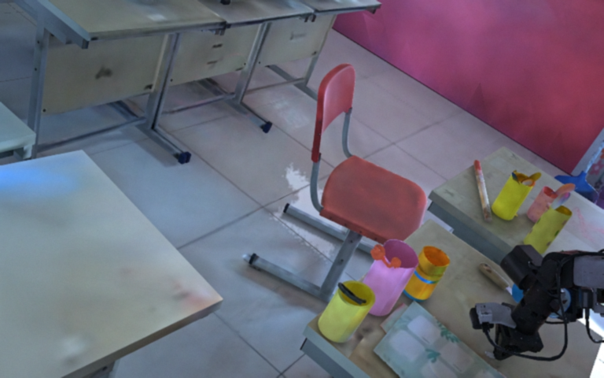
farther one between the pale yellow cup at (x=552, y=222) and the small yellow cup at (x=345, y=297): The pale yellow cup
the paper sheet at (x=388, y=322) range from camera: 1.23 metres
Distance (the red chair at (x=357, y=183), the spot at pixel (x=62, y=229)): 1.29 metres
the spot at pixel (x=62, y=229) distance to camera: 1.14 metres
